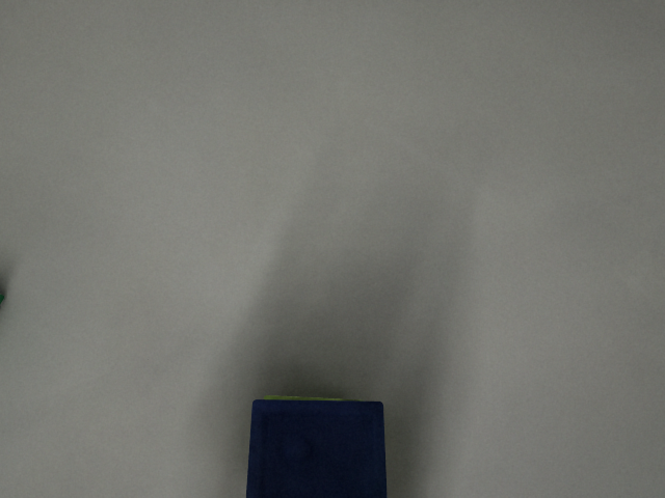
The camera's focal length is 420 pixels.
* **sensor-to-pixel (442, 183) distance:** 0.332 m
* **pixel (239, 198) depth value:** 0.323 m
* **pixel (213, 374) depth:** 0.275 m
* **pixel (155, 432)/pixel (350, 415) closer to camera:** pixel (350, 415)
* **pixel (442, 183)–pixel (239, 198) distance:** 0.159 m
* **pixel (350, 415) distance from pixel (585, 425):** 0.189 m
